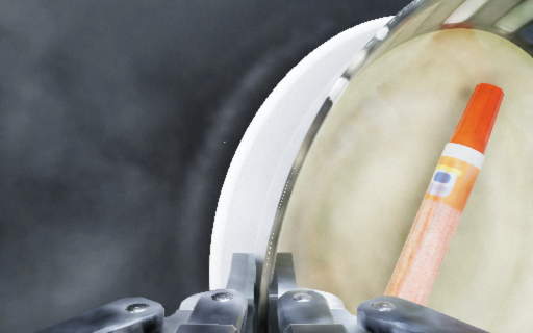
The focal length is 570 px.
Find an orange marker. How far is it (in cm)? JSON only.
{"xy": [458, 185], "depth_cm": 22.1}
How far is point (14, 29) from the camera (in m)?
0.169
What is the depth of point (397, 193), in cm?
23.7
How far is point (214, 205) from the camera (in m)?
0.210
